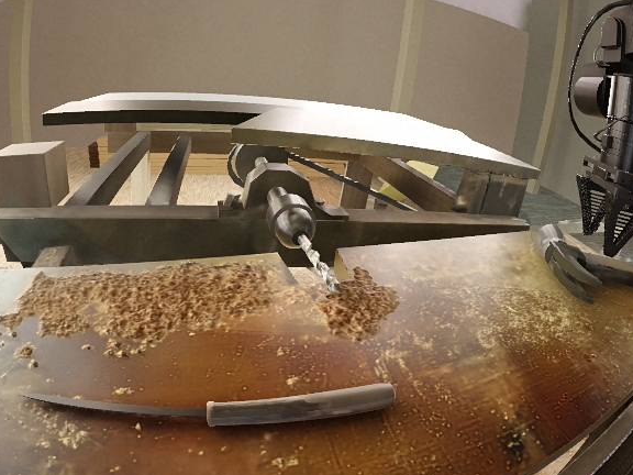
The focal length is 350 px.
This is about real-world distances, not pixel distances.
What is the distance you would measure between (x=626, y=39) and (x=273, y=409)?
0.479 metres

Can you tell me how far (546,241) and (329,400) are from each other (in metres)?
0.375

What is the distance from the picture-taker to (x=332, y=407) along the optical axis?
0.636 feet

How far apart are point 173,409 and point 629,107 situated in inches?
19.73

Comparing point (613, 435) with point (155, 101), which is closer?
point (613, 435)

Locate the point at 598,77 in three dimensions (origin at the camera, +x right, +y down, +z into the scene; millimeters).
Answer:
(359, -199, 307)

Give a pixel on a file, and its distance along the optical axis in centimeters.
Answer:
[236, 410], 18.6 centimeters

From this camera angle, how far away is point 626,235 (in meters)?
0.286

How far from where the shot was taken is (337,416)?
0.198 m

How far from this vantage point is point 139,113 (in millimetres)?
649

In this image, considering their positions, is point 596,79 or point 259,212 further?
point 259,212

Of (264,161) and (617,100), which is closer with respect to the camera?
(617,100)

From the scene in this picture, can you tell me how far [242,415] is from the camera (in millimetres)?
185

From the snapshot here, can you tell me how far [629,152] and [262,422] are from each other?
0.437m

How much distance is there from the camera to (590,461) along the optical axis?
14.4 centimetres

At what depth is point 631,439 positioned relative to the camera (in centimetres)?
15.0

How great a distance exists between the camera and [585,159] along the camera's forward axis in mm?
345

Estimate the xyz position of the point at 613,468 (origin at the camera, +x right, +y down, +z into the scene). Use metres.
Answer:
(0.194, 0.153, 0.132)
